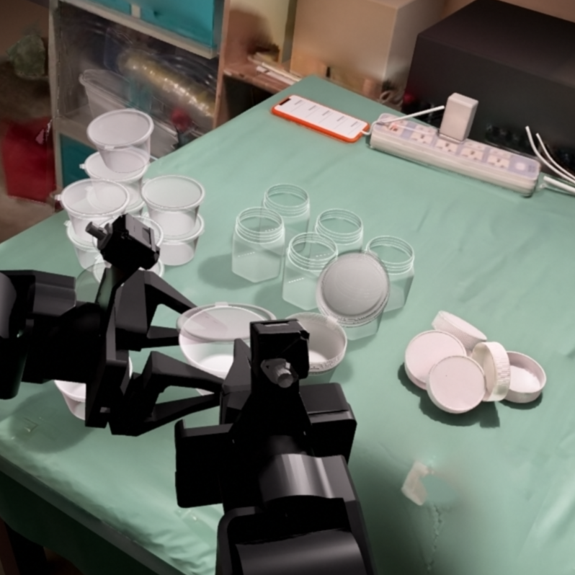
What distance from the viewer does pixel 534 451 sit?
26.38 inches

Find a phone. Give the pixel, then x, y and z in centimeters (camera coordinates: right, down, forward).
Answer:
(336,128), at (7.6, -24.8, 111.0)

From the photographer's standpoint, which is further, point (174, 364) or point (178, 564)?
point (178, 564)

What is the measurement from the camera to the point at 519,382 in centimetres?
73.4

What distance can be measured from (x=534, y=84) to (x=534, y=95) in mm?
17

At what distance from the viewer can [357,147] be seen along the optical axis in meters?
1.086

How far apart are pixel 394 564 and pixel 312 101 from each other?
0.807 m

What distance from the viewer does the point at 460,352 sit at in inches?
28.15

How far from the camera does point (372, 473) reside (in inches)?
24.92

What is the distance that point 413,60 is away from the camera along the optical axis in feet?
3.840

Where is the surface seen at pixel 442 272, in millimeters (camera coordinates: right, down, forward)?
(189, -18, 868)

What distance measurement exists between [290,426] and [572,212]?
759 millimetres

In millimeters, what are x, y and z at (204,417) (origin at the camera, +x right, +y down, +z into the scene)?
(-77, 122, 662)

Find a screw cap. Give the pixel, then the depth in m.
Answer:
(449, 380), 0.690 m

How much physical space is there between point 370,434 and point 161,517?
208mm

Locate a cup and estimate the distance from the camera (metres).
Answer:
(132, 149), 0.783 metres

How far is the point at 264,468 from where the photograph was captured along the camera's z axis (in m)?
0.363

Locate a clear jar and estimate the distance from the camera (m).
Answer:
[252,223], 0.834 m

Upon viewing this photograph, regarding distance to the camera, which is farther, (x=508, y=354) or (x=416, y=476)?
(x=508, y=354)

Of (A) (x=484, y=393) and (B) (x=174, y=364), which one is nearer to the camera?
(B) (x=174, y=364)

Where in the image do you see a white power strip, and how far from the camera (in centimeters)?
[465, 159], 103.4 centimeters

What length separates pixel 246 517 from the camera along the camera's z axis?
1.144ft
